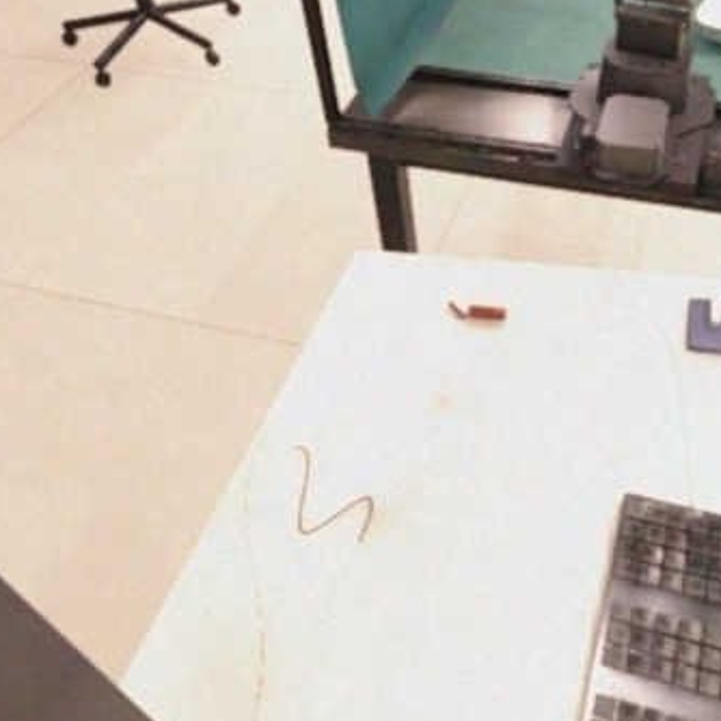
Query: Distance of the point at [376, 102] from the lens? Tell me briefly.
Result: Looks like 1150 mm.
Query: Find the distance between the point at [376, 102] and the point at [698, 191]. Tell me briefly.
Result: It's about 481 mm.
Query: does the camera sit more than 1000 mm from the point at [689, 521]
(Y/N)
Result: N.
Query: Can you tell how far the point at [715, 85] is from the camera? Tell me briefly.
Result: Somewhere near 1125 mm.
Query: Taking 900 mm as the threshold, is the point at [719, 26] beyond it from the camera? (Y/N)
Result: Y.
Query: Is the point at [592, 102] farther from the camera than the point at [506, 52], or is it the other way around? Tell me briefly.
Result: The point at [506, 52] is more distant.
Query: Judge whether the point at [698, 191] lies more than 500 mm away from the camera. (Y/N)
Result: Y.
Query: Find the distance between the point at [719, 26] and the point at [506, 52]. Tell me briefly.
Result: Roughly 345 mm.
